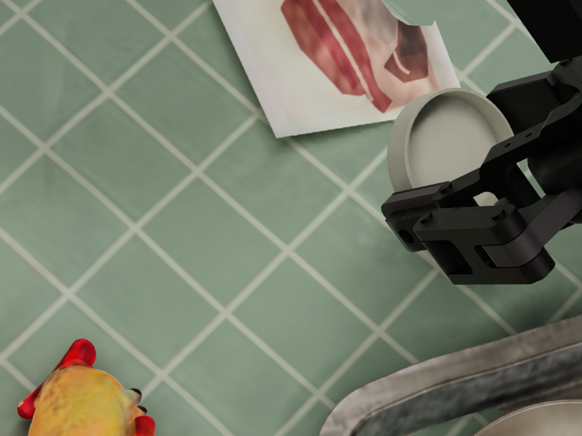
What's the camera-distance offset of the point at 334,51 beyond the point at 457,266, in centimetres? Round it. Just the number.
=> 16
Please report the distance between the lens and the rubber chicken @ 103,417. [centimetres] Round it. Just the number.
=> 93
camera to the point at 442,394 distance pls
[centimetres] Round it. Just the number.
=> 100
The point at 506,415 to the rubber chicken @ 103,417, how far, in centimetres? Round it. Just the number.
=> 16
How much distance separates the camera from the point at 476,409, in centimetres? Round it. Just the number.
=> 101
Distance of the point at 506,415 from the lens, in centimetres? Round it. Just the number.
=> 100
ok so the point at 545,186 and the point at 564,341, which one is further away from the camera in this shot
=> point at 564,341
